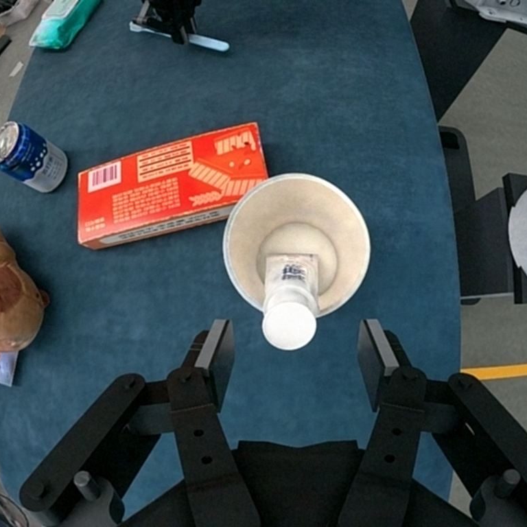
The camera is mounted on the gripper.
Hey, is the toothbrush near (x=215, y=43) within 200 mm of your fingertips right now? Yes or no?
No.

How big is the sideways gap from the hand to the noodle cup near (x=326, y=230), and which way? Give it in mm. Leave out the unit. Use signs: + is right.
34

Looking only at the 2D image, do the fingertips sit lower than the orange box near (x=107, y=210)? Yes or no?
Yes.

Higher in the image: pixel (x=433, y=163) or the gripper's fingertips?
Pixel (x=433, y=163).

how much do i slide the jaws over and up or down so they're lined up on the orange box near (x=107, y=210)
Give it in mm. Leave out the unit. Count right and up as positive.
(-202, 28)

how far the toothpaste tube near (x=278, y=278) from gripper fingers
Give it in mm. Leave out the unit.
86

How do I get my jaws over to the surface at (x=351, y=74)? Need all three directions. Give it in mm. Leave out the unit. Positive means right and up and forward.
(77, 188, 335)

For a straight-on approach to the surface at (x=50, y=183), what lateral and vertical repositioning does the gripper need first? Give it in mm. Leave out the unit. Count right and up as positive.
(-328, 62)

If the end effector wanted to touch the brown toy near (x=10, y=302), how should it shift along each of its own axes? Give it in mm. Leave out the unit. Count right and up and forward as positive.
(-314, -52, 119)

